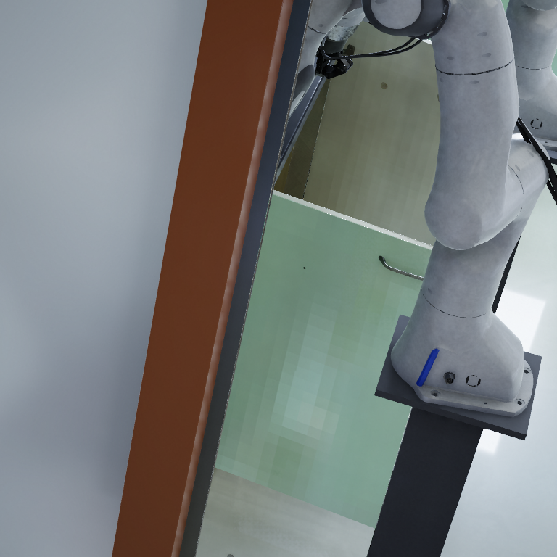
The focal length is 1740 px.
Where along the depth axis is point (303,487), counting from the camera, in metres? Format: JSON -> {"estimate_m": 3.47}
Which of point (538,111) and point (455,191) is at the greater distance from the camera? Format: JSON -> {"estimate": "point (538,111)"}
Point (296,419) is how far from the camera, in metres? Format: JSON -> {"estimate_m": 3.38}
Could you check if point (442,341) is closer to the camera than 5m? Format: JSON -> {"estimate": true}
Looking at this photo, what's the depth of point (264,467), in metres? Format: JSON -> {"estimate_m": 3.48}
